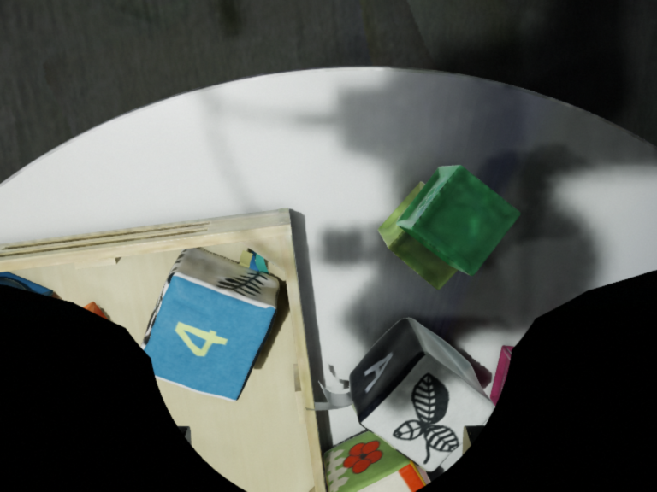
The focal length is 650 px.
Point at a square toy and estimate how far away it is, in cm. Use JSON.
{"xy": [230, 313], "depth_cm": 45.6}
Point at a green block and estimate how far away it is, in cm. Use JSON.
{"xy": [464, 201], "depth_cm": 43.2}
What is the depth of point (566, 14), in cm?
122.2
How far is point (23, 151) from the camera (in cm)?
121.1
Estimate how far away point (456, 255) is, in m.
0.433
